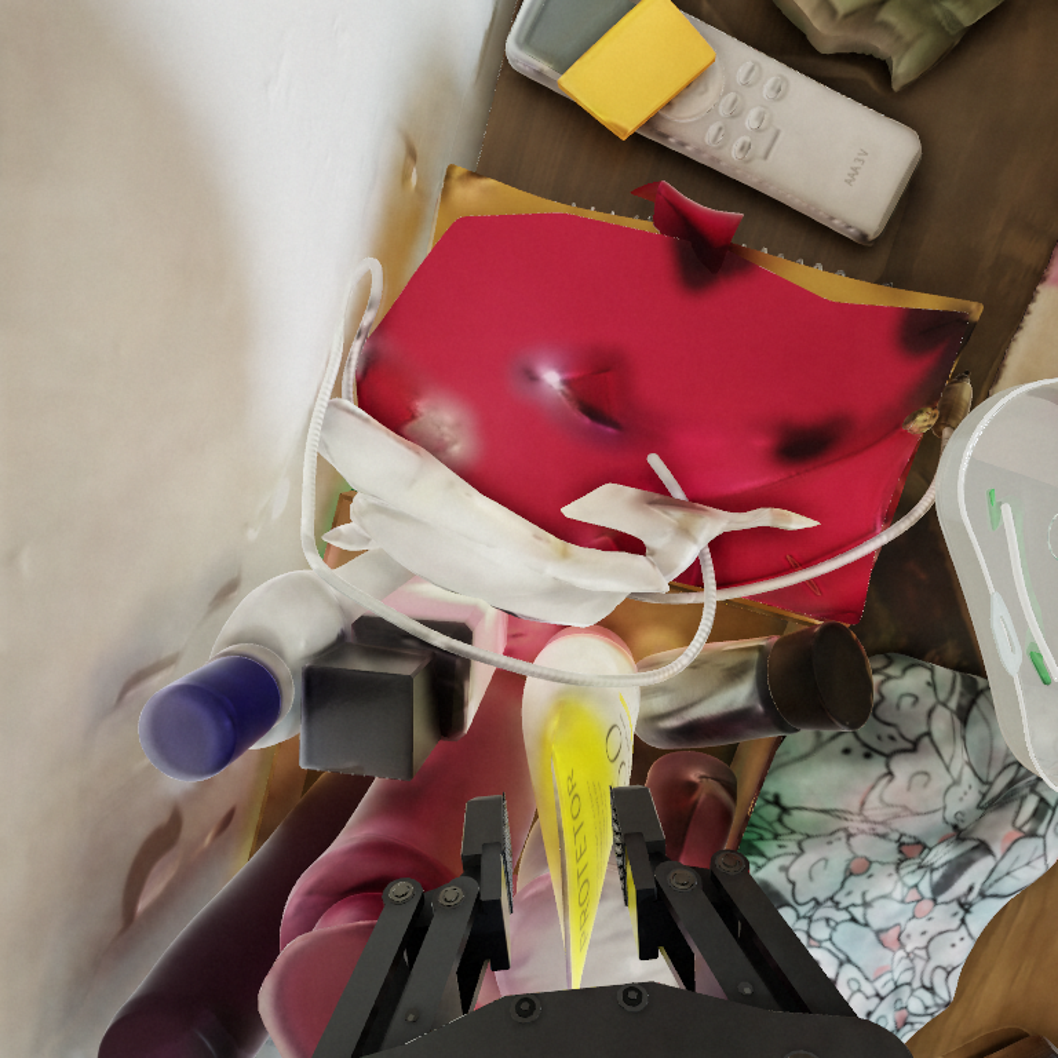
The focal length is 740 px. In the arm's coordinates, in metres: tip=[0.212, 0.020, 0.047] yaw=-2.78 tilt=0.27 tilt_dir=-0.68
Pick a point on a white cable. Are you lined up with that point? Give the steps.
White cable: at (524, 667)
Spot straight below the gripper: (563, 784)
Error right in the picture ≈ -0.014 m
Error up in the picture ≈ 0.016 m
Picture right, in the arm's axes = (cos(yaw), sin(yaw)) = (cos(-2.78), sin(-2.78)) = (-0.935, -0.354)
Picture up, in the arm's axes = (-sin(yaw), cos(yaw)) = (0.354, -0.935)
Move = error right × picture right + error up × picture up = -0.014 × (-0.935, -0.354) + 0.016 × (0.354, -0.935) = (0.019, -0.010) m
Goal = tip + move = (0.212, 0.020) + (0.019, -0.010) = (0.231, 0.010) m
Length of the move = √(0.019² + (-0.010)²) = 0.021 m
Lined up (within 0.02 m)? 0.021 ≥ 0.02, so no
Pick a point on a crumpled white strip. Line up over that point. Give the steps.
Crumpled white strip: at (488, 543)
Spot straight below the gripper: (563, 784)
Error right in the picture ≈ -0.030 m
Error up in the picture ≈ 0.049 m
Picture right, in the arm's axes = (cos(yaw), sin(yaw)) = (cos(-2.78), sin(-2.78)) = (-0.935, -0.354)
Picture up, in the arm's axes = (-sin(yaw), cos(yaw)) = (0.354, -0.935)
Move = error right × picture right + error up × picture up = -0.030 × (-0.935, -0.354) + 0.049 × (0.354, -0.935) = (0.045, -0.035) m
Goal = tip + move = (0.212, 0.020) + (0.045, -0.035) = (0.257, -0.015) m
Length of the move = √(0.045² + (-0.035)²) = 0.057 m
Lined up already (within 0.02 m)? 0.057 ≥ 0.02, so no
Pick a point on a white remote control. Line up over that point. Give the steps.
White remote control: at (751, 108)
Spot straight below the gripper: (563, 784)
Error right in the picture ≈ 0.080 m
Error up in the picture ≈ 0.211 m
Picture right, in the arm's axes = (cos(yaw), sin(yaw)) = (cos(-2.78), sin(-2.78)) = (-0.935, -0.354)
Picture up, in the arm's axes = (-sin(yaw), cos(yaw)) = (0.354, -0.935)
Move = error right × picture right + error up × picture up = 0.080 × (-0.935, -0.354) + 0.211 × (0.354, -0.935) = (0.000, -0.226) m
Goal = tip + move = (0.212, 0.020) + (0.000, -0.226) = (0.212, -0.206) m
Length of the move = √(0.000² + (-0.226)²) = 0.226 m
Lined up already (within 0.02 m)? 0.226 ≥ 0.02, so no
